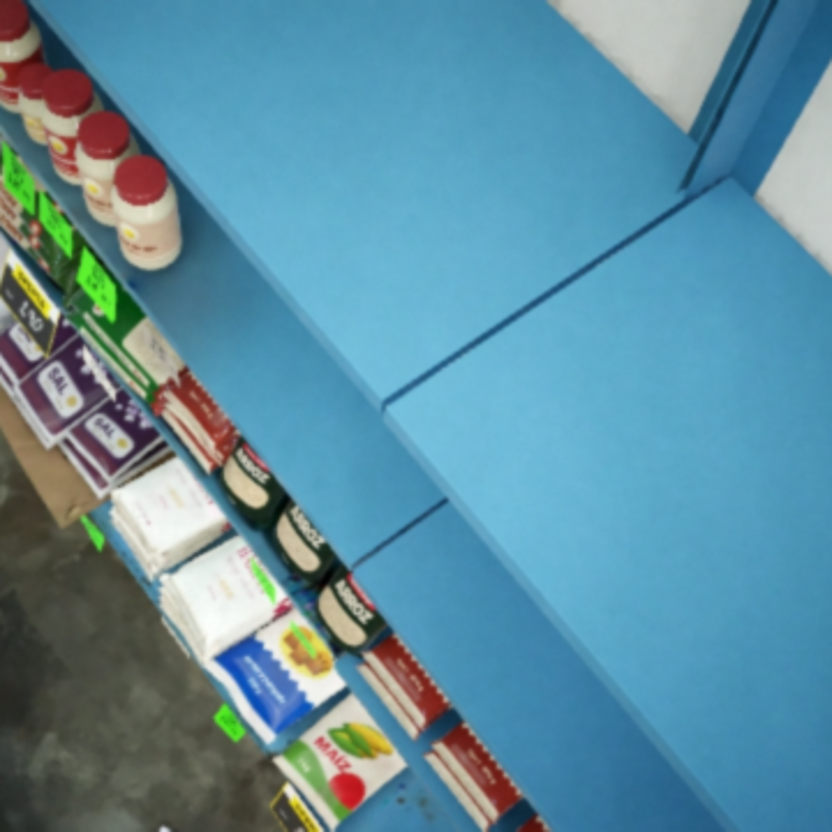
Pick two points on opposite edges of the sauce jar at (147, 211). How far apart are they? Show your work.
Real size ≈ 7.2 cm
Edges: (116, 218), (177, 205)
Size in the image = sqrt((177 - 116)^2 + (218 - 205)^2) = 62 px
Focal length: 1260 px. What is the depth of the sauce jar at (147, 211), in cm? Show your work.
Distance = focal length * real size / size in the image = 1260 * 7.2 / 62 = 146.3 cm
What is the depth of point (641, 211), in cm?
112.4
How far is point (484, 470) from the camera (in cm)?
100.3
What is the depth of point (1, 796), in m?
2.217
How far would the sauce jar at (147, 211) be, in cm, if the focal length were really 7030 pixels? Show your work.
Distance = focal length * real size / size in the image = 7030 * 7.2 / 62 = 816.4 cm
